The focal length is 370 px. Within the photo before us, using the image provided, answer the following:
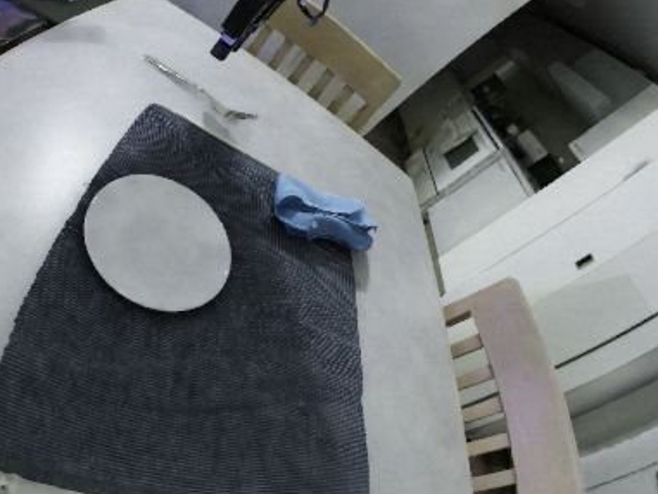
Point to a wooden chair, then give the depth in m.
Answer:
(505, 316), 0.579 m

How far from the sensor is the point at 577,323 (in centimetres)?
142.3

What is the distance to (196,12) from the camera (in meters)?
1.278

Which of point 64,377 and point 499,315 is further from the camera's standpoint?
point 499,315

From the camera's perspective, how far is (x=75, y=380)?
0.649 ft

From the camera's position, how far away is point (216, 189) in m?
0.400

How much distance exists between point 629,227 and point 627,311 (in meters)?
0.451

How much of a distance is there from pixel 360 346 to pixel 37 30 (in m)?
0.628

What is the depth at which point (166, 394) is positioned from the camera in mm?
239

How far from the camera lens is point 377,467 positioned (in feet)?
1.074

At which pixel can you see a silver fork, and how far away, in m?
[242, 116], 0.495 m

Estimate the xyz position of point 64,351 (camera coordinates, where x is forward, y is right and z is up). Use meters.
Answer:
(0.203, -0.183, -0.066)

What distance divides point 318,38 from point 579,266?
5.219 feet

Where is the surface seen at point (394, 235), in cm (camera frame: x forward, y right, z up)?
(64.2, 11.4, 2.0)

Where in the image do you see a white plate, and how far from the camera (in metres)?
(166, 261), 0.300 metres

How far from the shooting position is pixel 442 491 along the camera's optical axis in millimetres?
363

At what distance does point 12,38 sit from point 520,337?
0.882m

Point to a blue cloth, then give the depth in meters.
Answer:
[303, 209], 0.438 meters

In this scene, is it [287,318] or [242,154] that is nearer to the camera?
[287,318]

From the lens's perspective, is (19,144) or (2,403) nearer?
(2,403)

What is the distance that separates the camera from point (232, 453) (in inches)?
9.65
